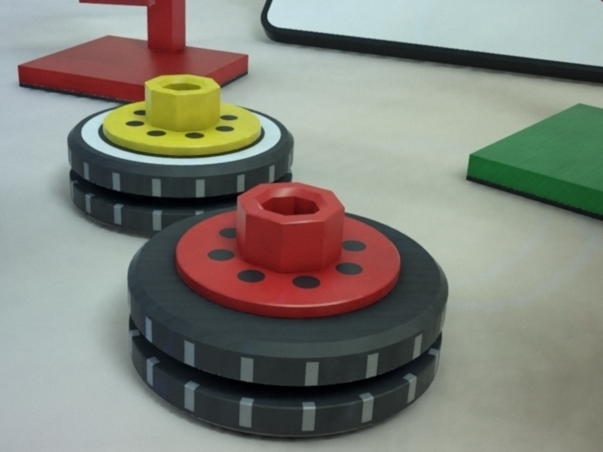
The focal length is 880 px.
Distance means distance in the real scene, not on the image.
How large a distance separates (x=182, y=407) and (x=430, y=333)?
0.053m

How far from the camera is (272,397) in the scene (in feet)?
0.572

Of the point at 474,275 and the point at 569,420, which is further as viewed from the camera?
the point at 474,275

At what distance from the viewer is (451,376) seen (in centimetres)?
20.1

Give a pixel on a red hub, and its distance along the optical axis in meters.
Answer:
(274, 270), 0.187 meters

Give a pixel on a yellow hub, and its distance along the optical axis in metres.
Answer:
(184, 111), 0.267 metres

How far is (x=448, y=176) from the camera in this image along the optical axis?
32.0 centimetres

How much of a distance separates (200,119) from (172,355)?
11.1 cm

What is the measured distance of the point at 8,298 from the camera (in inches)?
8.74

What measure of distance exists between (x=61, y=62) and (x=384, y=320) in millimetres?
271

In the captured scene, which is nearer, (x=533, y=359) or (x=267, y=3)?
(x=533, y=359)

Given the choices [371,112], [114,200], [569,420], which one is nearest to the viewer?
[569,420]

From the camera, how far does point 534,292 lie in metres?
0.241

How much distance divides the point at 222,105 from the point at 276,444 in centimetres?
15.0

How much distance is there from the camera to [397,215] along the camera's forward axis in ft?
0.933

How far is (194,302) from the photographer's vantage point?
0.590 ft

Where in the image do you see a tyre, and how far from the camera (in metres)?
[405, 331], 0.176 metres

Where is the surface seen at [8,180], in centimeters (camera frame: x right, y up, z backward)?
(-9.9, 1.5, -29.4)

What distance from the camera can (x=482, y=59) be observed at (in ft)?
1.515

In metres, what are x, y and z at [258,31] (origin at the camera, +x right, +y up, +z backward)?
(-0.026, 0.117, -0.530)
